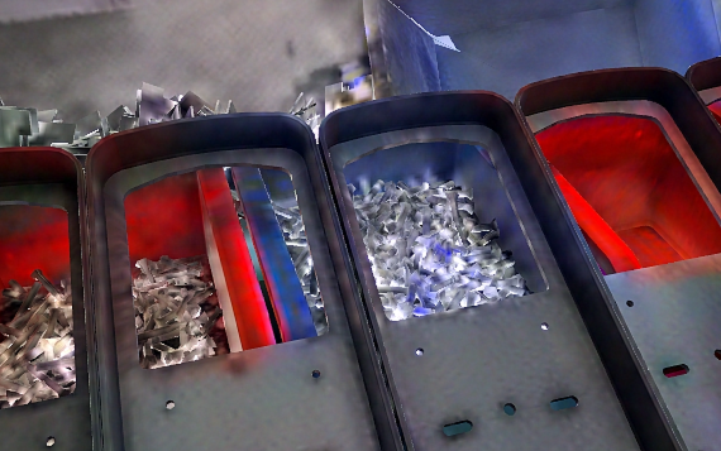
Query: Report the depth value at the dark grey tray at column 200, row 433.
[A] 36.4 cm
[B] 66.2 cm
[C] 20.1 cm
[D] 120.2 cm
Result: C
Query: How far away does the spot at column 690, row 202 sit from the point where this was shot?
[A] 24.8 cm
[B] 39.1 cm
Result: B
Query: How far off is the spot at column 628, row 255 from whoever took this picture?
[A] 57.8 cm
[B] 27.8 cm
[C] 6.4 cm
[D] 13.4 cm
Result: B
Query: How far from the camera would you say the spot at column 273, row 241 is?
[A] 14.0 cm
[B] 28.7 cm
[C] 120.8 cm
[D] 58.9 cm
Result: B
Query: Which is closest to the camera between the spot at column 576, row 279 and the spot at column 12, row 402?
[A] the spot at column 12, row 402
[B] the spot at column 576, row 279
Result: B
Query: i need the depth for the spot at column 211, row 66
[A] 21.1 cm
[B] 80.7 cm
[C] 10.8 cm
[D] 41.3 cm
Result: D
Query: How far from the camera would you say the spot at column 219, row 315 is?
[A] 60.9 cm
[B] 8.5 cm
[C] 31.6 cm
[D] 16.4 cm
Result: C
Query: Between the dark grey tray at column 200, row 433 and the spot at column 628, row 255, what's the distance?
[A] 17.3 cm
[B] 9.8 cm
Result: A
